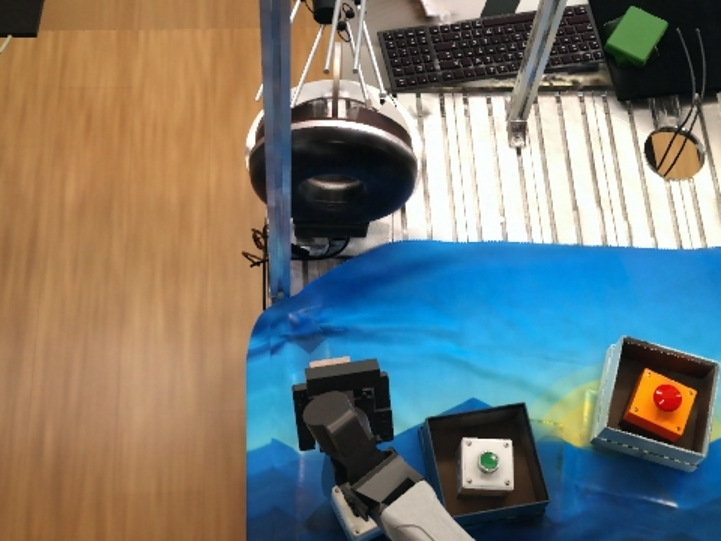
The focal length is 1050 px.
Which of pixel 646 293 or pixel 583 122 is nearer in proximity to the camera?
pixel 646 293

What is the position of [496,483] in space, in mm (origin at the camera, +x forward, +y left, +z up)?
(1436, -185, -289)

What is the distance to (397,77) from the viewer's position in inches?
70.98

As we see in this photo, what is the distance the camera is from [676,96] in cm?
181.8

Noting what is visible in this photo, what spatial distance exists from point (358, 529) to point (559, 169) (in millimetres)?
701

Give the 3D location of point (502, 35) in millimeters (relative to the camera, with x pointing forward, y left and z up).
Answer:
(1847, -248, 411)

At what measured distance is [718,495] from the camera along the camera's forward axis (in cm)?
152.2

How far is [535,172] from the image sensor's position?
1.741 m

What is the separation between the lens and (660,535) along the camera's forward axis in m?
1.495

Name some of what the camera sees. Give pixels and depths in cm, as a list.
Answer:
- green block (625,33): 182.6 cm
- orange button box (666,409): 148.0 cm
- white button box (494,469): 143.2 cm
- keyboard (452,54): 182.9 cm

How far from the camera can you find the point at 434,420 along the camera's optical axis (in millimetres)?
1485

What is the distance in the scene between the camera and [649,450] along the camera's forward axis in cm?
150.6

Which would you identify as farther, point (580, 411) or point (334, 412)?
point (580, 411)

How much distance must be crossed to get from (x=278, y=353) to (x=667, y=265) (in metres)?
0.631

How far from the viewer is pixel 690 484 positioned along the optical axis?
5.010 ft

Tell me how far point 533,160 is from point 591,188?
10.4cm

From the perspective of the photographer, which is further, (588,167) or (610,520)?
(588,167)

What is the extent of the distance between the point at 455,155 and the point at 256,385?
513 millimetres
